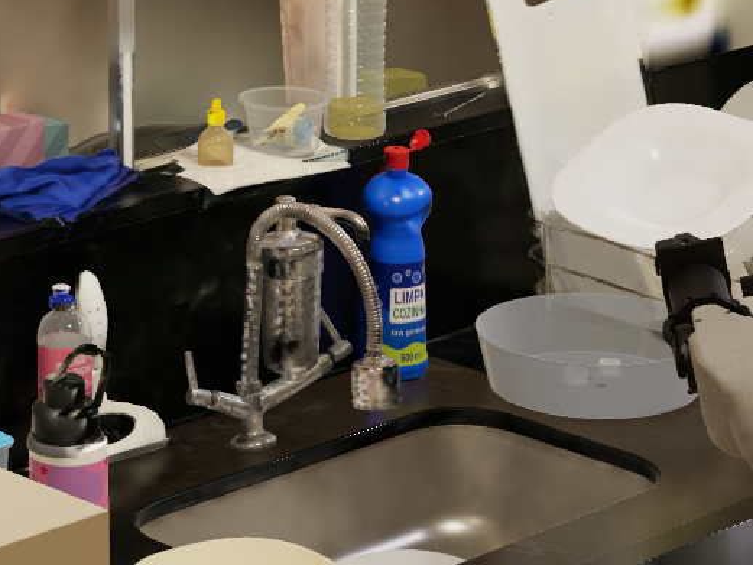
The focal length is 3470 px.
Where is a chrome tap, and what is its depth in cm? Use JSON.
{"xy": [295, 281], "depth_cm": 366.4}
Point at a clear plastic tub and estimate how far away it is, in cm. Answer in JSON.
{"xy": [288, 110], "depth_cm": 381.4}
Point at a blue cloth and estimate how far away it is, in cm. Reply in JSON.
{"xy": [71, 195], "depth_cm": 365.2}
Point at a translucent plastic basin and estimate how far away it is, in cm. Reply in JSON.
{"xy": [571, 379], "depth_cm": 377.0}
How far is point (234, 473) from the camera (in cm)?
362.4
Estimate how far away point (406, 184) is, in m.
3.87
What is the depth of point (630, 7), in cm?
423.2
